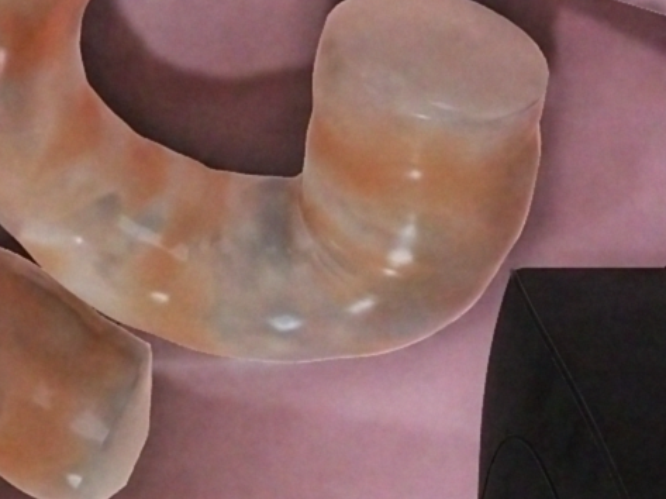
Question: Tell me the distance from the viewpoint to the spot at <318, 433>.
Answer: 0.155 m

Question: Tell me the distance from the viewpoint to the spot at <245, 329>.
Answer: 0.127 m

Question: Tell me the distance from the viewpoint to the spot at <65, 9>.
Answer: 0.107 m

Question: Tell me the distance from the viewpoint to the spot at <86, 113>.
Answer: 0.118 m

